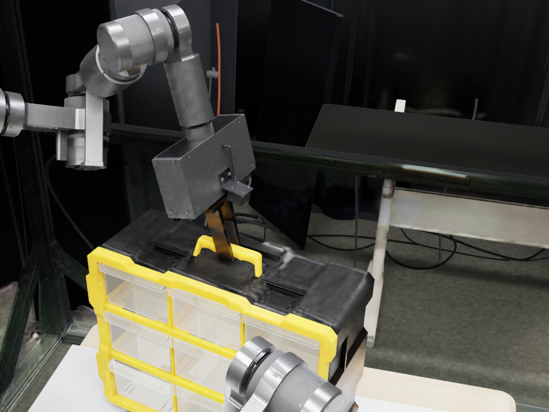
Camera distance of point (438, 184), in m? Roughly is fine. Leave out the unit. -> 1.8
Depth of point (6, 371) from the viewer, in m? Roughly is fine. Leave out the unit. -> 2.0
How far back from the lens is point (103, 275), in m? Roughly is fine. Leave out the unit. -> 1.1
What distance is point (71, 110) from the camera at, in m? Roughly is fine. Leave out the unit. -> 1.1
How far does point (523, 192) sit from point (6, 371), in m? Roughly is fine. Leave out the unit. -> 1.5
